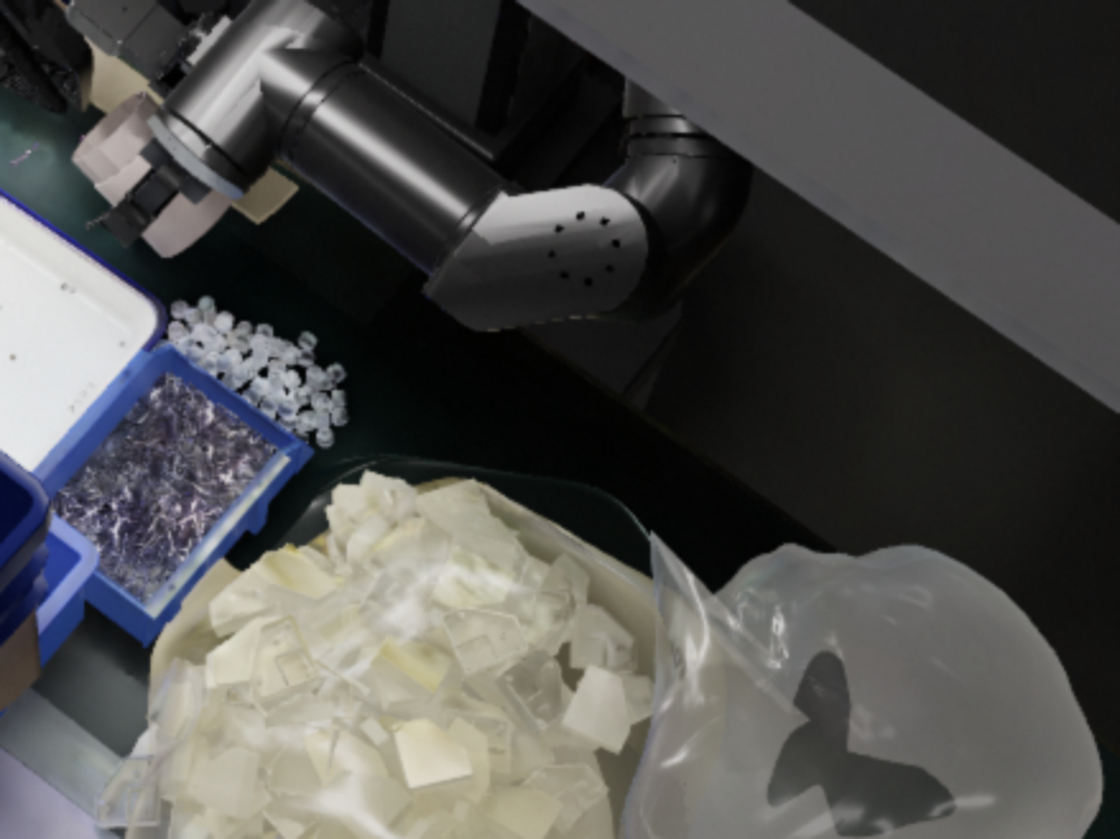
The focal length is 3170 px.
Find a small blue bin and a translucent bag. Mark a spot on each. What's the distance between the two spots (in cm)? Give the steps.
Small blue bin: pixel (144, 615), depth: about 217.3 cm
Translucent bag: pixel (789, 717), depth: about 213.5 cm
Offset across the image: about 44.2 cm
Depth offset = 217.3 - 213.5 = 3.8 cm
Total distance = sqrt(offset across the image^2 + depth offset^2) = sqrt(44.2^2 + 3.8^2) = 44.4 cm
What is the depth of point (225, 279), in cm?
234.8
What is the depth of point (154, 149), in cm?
215.7
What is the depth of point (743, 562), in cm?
228.7
